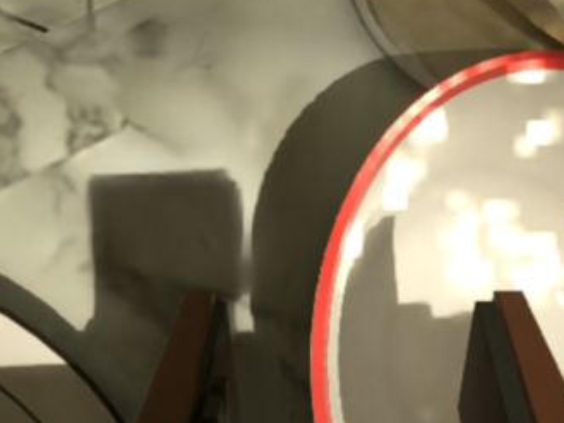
### What's the z-distance of point <139, 12> from the camera?
[A] 31.0 centimetres [B] 16.7 centimetres
[B]

### Please compute the straight-line distance between point <31, 410> and point <139, 12>.
[A] 20.2 centimetres [B] 9.4 centimetres
[B]

### How far apart, point to point, are point <186, 79> and point <71, 202>?
[A] 4.1 centimetres [B] 7.1 centimetres
[A]

### How much distance separates the camera from point <146, 122>?
[A] 34.2 centimetres [B] 16.3 centimetres [C] 3.7 centimetres [D] 7.7 centimetres
[B]

### Need depth of point <186, 79> from the camera.
[A] 4.2 centimetres [B] 2.1 centimetres [C] 8.4 centimetres [D] 16.7 centimetres
[D]

### How far does the camera sit from point <76, 177>?
[A] 15.6 centimetres [B] 30.0 centimetres
[A]

### Which lies at a shorter distance from the camera: point <400, 283> or point <31, 410>?
[A] point <31, 410> [B] point <400, 283>
[A]

